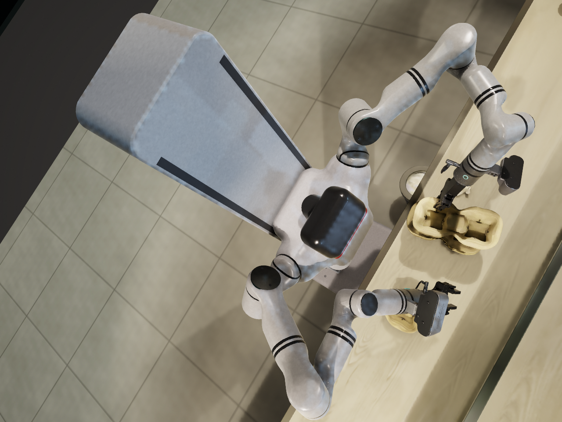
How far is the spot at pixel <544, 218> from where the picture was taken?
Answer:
1090mm
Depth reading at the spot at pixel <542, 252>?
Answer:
1067mm
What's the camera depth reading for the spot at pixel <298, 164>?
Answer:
973mm
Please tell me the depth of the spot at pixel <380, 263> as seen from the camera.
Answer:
1222mm
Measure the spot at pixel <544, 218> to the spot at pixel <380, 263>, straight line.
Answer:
484mm
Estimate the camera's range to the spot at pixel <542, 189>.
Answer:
1113mm
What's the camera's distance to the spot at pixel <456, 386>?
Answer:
1053mm
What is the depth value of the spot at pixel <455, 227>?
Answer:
1019mm
